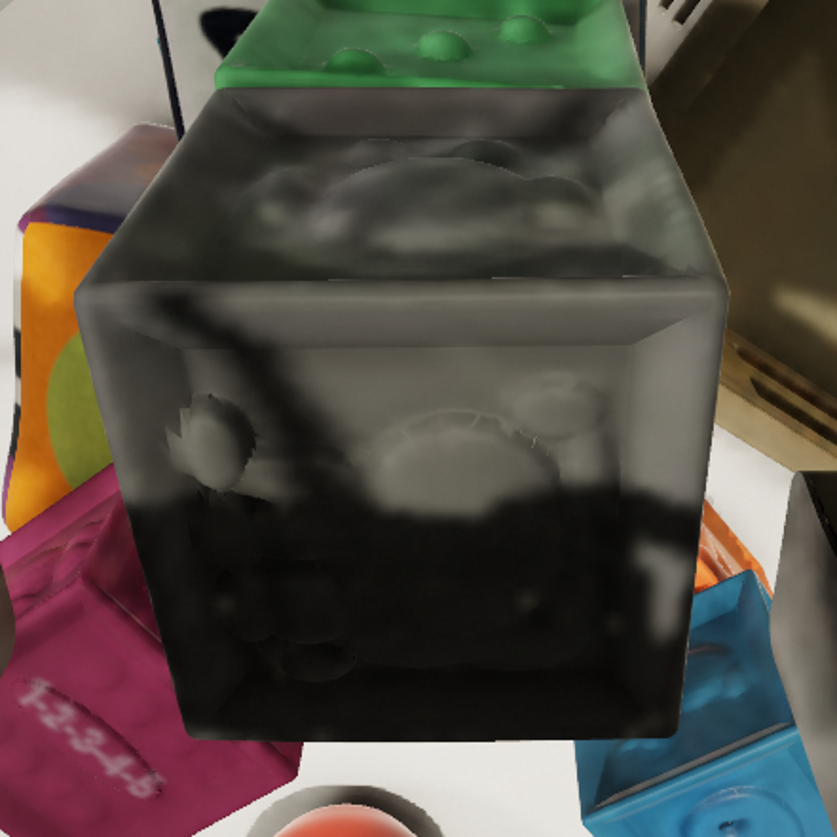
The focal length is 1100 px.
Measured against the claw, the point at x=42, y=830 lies left.
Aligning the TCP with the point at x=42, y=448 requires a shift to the left.
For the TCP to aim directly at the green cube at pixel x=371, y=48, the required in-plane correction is 0.7 centimetres to the left and 3.3 centimetres up.
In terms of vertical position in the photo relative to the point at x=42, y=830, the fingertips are further up.
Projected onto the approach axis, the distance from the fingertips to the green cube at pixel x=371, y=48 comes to 6.6 centimetres.
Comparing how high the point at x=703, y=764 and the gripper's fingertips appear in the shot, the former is lower.
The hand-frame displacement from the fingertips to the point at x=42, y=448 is 7.9 centimetres to the left, 4.9 centimetres down and 9.2 centimetres forward.
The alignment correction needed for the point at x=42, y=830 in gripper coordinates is 7.2 centimetres to the left and 10.1 centimetres down.
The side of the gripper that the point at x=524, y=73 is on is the right.
